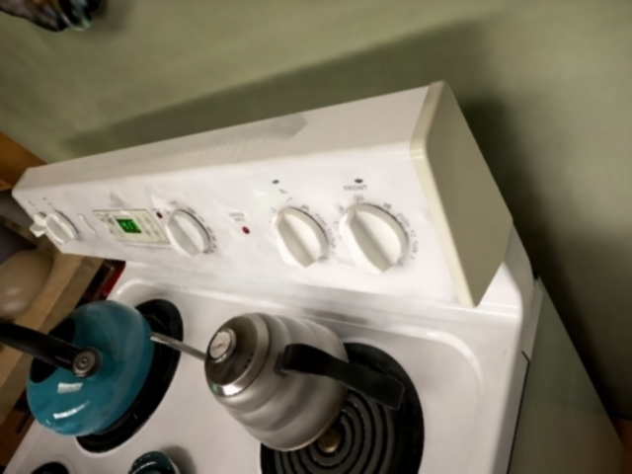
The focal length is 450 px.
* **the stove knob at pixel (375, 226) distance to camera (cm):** 31.2
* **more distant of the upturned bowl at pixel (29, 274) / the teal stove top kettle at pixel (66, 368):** upturned bowl
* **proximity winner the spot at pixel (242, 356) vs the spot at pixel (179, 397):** spot at pixel (242, 356)
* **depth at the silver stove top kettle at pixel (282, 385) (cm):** 42.6
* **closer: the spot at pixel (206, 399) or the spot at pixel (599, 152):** spot at pixel (599, 152)
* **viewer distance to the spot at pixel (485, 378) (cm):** 40.5
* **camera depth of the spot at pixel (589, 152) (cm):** 39.7
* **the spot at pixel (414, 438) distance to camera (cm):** 41.3
